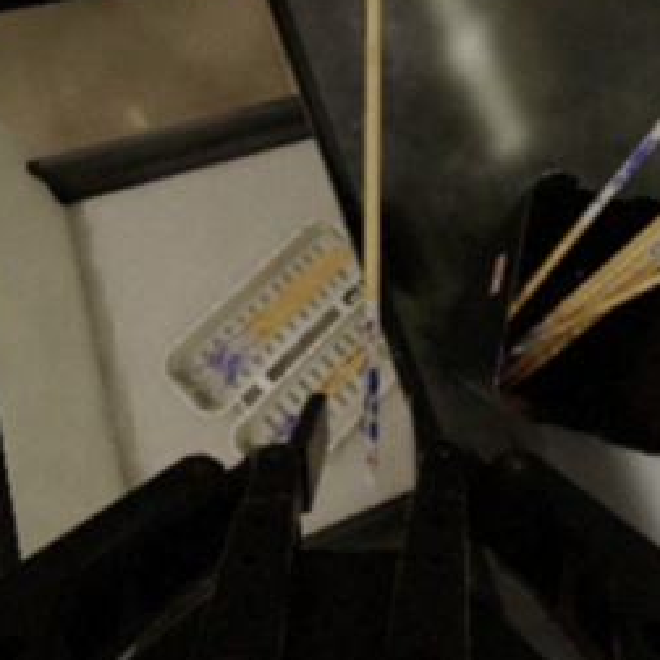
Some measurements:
- The surface at <189, 77> from the surface at <153, 446>, distance?
a. 61.2 cm
b. 31.2 cm
c. 119.8 cm
- c
- What's the distance to the surface at <150, 506> from the camera position?
a. 17.6 cm
b. 10.6 cm
c. 6.4 cm
- b
- What's the camera's distance to the surface at <171, 268>?
a. 33.4 cm
b. 55.2 cm
- b
- Compare the depth of the surface at <153, 446> and the surface at <422, 559>; which is closer to the camera?
a. the surface at <422, 559>
b. the surface at <153, 446>
- a
